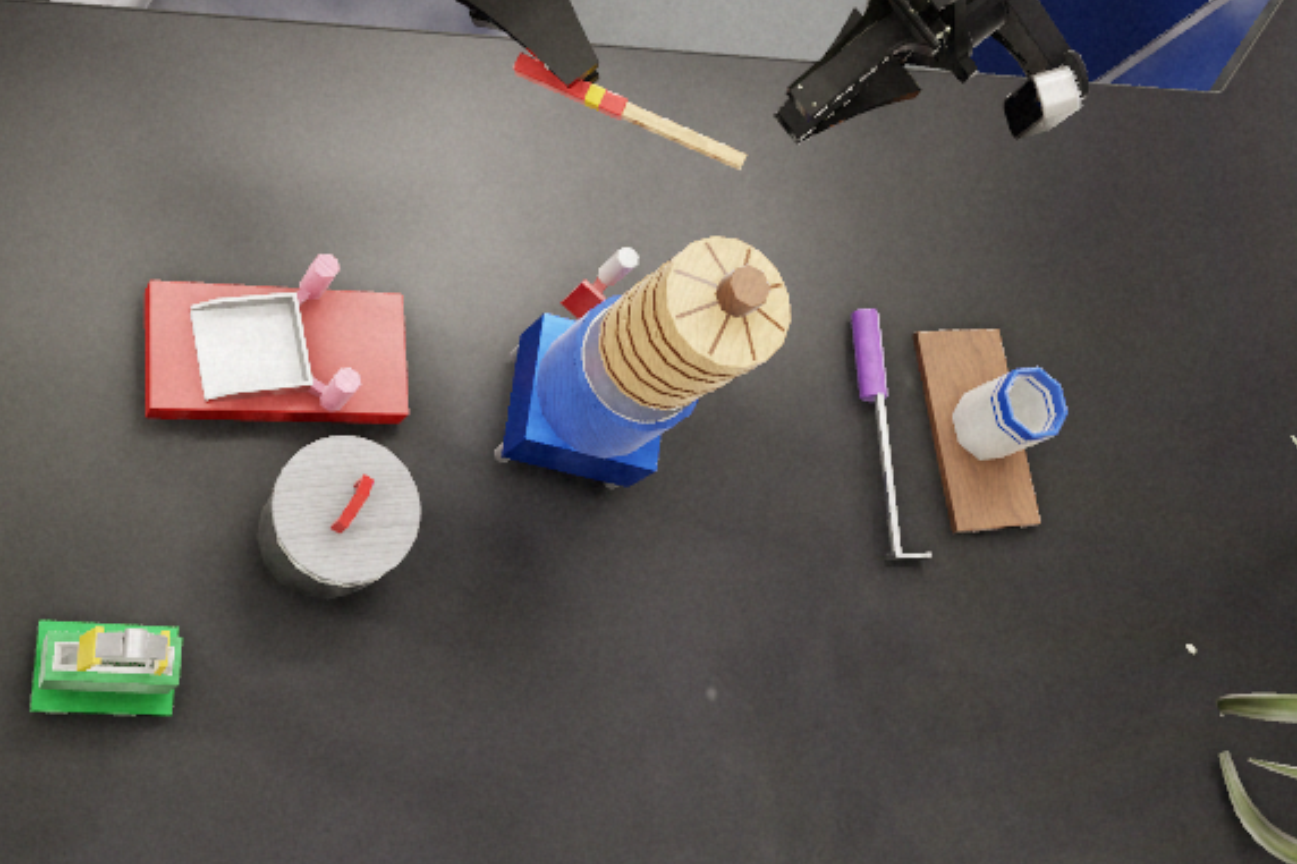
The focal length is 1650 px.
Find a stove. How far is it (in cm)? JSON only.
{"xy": [549, 404], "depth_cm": 99.6}
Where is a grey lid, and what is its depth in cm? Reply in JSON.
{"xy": [357, 488], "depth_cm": 92.2}
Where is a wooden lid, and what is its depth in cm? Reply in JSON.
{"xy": [715, 320], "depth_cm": 85.3}
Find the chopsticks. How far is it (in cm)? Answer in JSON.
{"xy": [636, 114], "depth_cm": 85.8}
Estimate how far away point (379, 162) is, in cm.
108.7
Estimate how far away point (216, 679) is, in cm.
95.4
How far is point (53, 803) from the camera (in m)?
0.902
